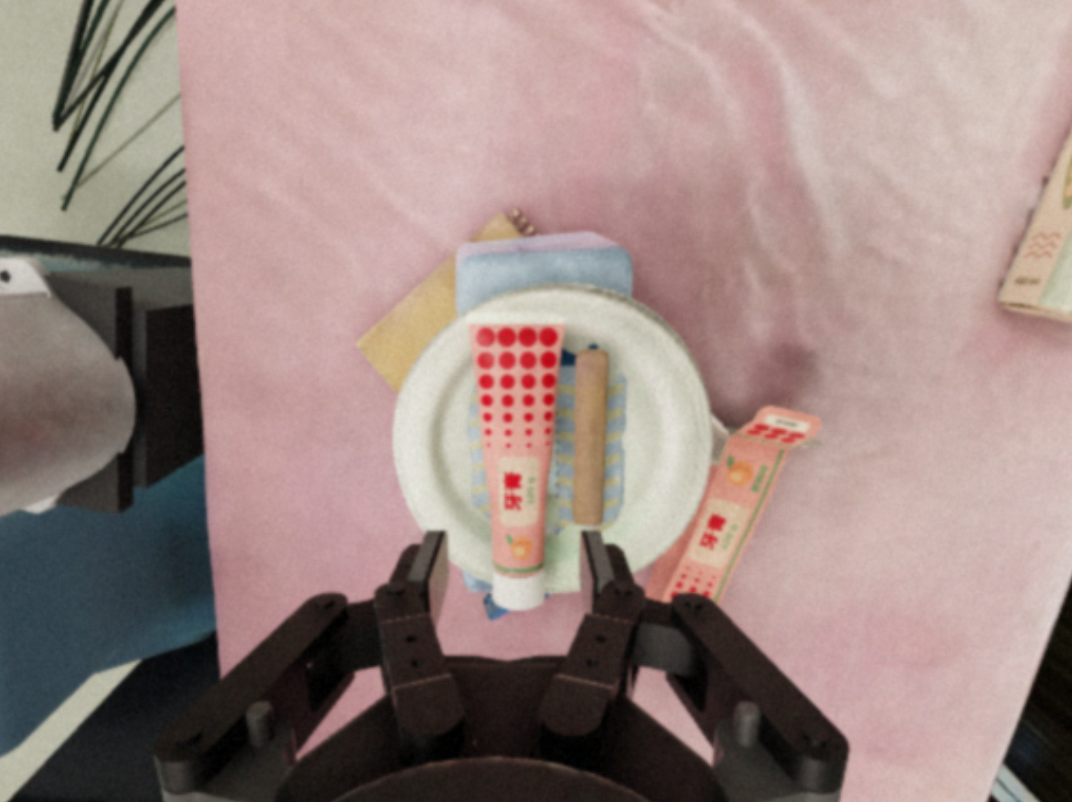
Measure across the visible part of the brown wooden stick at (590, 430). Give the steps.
True size ≈ 10.4 cm
Endpoints: (589, 526), (592, 348)
Size in the image = √((592 - 589)² + (526 - 348)²) = 178 px
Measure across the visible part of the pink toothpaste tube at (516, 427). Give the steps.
True size ≈ 14.1 cm
Endpoints: (516, 313), (516, 575)
Size in the image = 575 - 313 = 262 px
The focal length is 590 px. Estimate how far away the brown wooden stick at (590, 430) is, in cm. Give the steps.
Depth = focal length × true size / size in the image = 590 × 10.4 / 178 = 34.5 cm
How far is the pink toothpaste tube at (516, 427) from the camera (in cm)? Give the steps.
Depth = focal length × true size / size in the image = 590 × 14.1 / 262 = 31.8 cm
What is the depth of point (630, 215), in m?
0.404
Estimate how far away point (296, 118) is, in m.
0.386
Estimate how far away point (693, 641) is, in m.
0.148
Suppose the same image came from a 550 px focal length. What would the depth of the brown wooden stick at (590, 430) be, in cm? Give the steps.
Depth = focal length × true size / size in the image = 550 × 10.4 / 178 = 32.1 cm
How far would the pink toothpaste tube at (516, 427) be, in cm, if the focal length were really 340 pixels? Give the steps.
Depth = focal length × true size / size in the image = 340 × 14.1 / 262 = 18.3 cm
